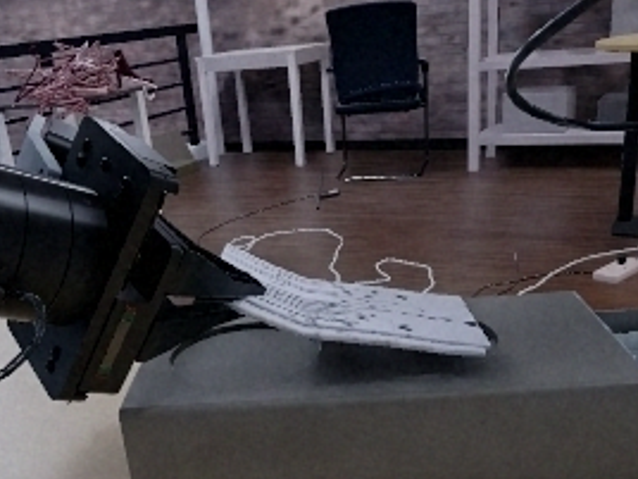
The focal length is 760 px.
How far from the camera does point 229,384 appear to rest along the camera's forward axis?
1.221ft

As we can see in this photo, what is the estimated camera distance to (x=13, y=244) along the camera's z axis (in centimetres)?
25.7

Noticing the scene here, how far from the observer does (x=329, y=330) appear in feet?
1.163

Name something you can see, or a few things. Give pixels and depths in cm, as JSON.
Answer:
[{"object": "white paper card", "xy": [286, 306], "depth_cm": 36.8}, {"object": "grey box", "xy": [422, 439], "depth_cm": 34.8}]

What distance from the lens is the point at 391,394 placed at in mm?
344

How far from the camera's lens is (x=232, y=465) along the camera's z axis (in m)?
0.351

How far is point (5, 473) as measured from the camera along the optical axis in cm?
42.4

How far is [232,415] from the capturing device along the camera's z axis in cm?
34.4
